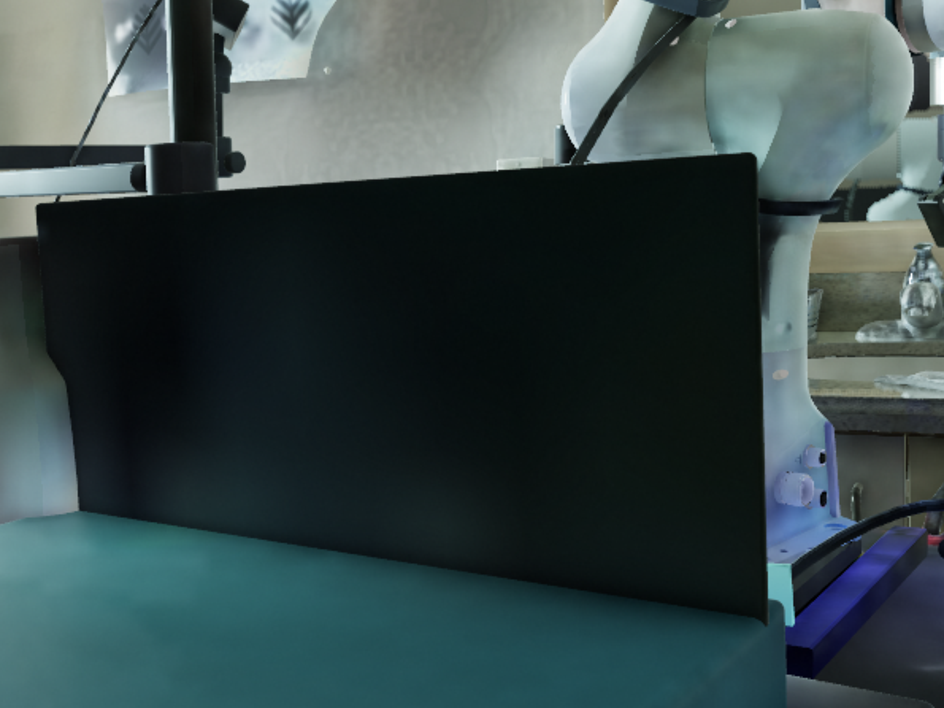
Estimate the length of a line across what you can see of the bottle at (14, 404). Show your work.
Physical size ≈ 15.7 cm
Edge pixels: (4, 236), (22, 518)
Size in the image = √((22 - 4)² + (518 - 236)²) = 283 px
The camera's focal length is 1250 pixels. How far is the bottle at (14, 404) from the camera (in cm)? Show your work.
Depth = focal length · physical size / size in the image = 1250 · 15.7 / 283 = 69.3 cm
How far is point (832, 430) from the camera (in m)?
0.93
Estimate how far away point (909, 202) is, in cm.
162.3
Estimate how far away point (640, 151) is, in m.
0.95
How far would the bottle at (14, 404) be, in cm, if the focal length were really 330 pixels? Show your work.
Depth = focal length · physical size / size in the image = 330 · 15.7 / 283 = 18.3 cm
